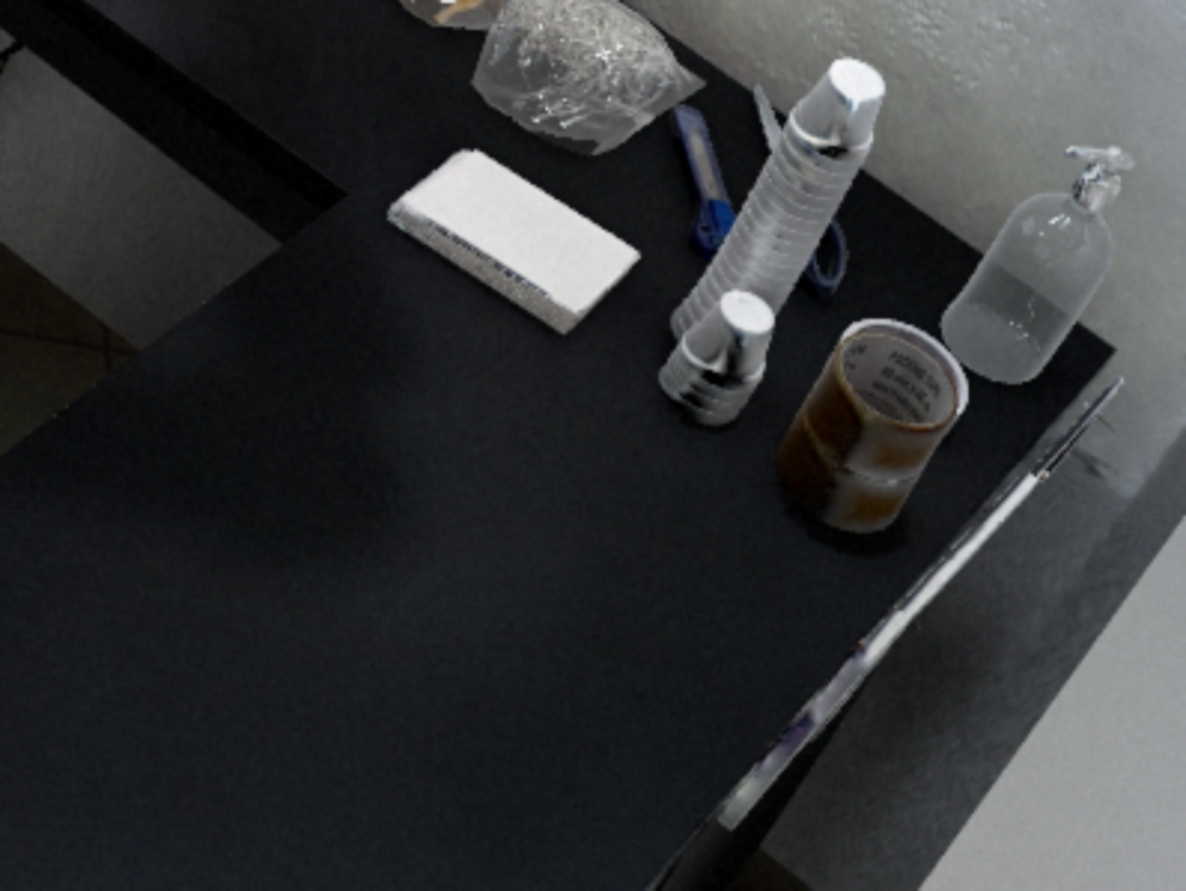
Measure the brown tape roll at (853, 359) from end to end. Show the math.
Real span ≈ 8.3 cm
Endpoints: (822, 371), (938, 440)
Apparent span = sqrt((938 - 822)^2 + (440 - 371)^2) = 135 px
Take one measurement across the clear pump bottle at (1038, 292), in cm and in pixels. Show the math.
Real span ≈ 7.2 cm
Endpoints: (985, 256), (1077, 318)
Apparent span = sqrt((1077 - 985)^2 + (318 - 256)^2) = 111 px
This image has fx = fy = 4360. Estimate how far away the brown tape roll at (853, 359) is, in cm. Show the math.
Depth = focal length * real span / apparent span = 4360 * 8.3 / 135 = 268.1 cm
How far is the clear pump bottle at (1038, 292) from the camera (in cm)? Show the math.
Depth = focal length * real span / apparent span = 4360 * 7.2 / 111 = 282.8 cm
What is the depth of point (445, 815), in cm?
244.9
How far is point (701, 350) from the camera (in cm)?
274.2
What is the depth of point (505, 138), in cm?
290.4
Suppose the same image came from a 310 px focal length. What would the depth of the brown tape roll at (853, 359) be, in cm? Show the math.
Depth = focal length * real span / apparent span = 310 * 8.3 / 135 = 19.1 cm
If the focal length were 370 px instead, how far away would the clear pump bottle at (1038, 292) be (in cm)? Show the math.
Depth = focal length * real span / apparent span = 370 * 7.2 / 111 = 24.0 cm
